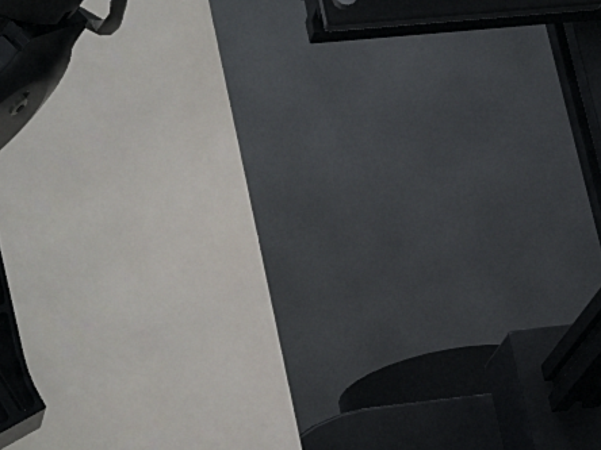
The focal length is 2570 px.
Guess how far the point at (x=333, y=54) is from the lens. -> roughly 1.86 m
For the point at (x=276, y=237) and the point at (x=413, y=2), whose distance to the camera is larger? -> the point at (x=276, y=237)
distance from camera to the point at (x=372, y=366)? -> roughly 1.77 m
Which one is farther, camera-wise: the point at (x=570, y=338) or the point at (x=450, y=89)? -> the point at (x=450, y=89)
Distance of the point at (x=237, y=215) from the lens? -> roughly 0.97 m
